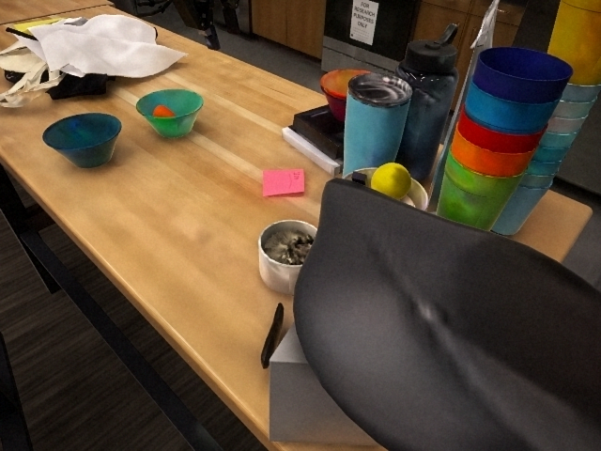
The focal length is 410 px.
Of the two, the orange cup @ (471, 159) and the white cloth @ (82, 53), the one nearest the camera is the orange cup.
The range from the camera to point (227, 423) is 138.1 centimetres.
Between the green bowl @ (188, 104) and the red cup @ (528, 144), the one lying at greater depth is the green bowl.
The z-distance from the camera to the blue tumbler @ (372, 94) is 55.0 centimetres.
